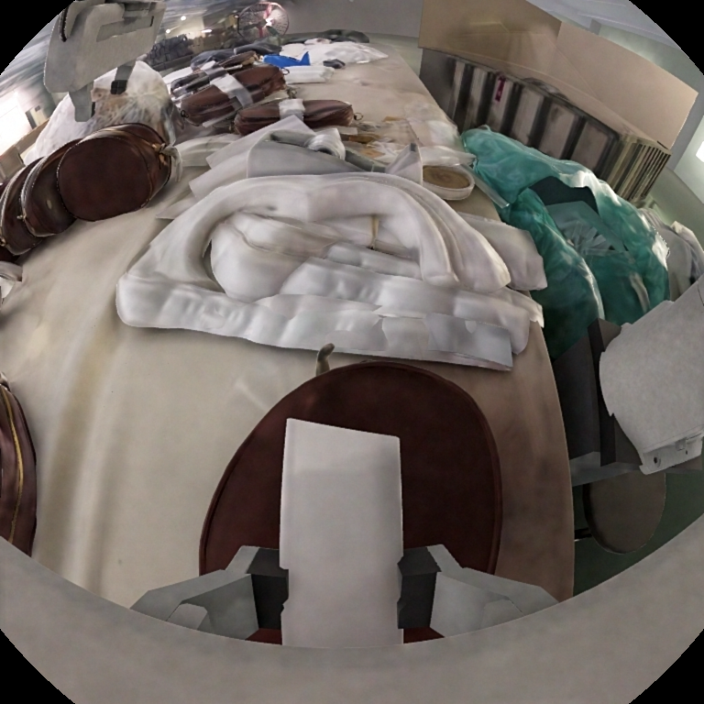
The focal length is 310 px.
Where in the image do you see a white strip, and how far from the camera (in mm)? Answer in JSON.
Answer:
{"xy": [364, 514], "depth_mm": 70}

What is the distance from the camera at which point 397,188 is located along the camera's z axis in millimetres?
286

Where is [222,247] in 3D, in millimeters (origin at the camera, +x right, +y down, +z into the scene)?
(-141, -113, 302)

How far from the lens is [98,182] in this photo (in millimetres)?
330

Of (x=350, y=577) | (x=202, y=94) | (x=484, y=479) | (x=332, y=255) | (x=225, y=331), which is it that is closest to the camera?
(x=350, y=577)

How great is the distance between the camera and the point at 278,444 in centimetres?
16.1

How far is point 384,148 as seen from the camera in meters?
0.445

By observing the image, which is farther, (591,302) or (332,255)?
(591,302)

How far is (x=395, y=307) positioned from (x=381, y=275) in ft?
0.139

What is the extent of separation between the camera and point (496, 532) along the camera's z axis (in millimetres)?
133

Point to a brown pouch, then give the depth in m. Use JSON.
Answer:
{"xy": [119, 186], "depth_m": 0.348}

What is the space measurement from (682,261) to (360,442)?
1.223 m

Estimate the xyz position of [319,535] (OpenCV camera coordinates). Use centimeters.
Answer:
(-0.8, 4.4, 6.5)

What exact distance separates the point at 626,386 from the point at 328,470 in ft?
0.999

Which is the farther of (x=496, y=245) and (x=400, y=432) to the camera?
(x=496, y=245)

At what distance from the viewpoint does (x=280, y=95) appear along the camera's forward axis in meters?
0.512

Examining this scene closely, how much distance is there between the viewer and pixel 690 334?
141 millimetres

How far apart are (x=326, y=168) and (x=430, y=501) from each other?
0.344 meters

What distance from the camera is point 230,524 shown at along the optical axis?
0.140m
